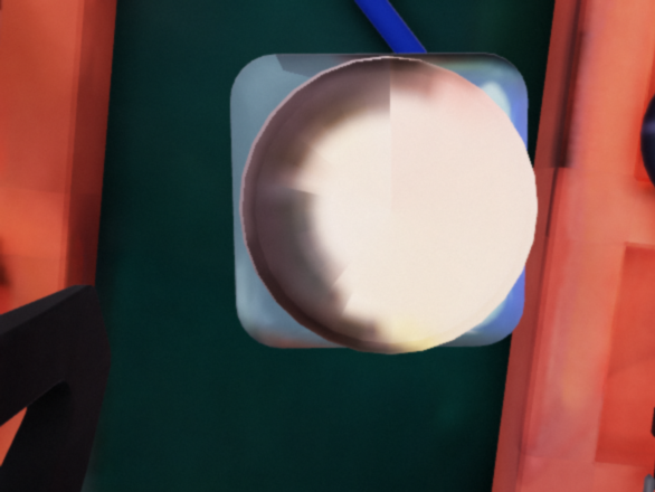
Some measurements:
Relative to the hand, does the point at <106, 50> fall on the left or right? Answer: Left
Relative to the hand, does the point at <31, 87> fall on the left or right? Answer: Left
Relative to the hand, does the point at <588, 157> fall on the left or right? Answer: Right
I need the approach-axis distance from the fingertips to the point at <31, 87>. Use cm. No need to be exact. Spell it out. Answer: Eleven centimetres
how far do the fingers have to go forward to get to the point at <588, 157>
Use cm. No need to be exact. Spell it out. Answer: Ten centimetres
In gripper-forward terms, how far away is the point at <106, 50> from the tips? Use cm. No need to be exact. Spell it out. Answer: Thirteen centimetres
